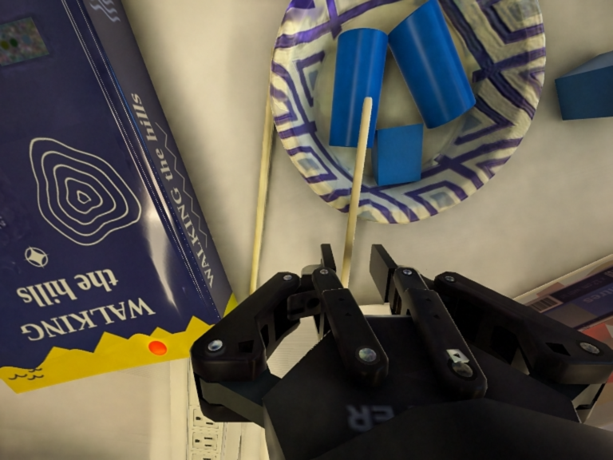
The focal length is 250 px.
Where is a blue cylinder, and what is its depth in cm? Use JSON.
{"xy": [413, 40], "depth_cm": 13.5}
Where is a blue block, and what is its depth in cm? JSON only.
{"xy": [398, 148], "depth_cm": 16.2}
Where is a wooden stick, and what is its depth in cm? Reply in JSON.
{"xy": [361, 149], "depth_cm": 13.3}
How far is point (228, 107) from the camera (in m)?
0.172
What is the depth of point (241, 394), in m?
0.073
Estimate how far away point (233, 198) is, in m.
0.193
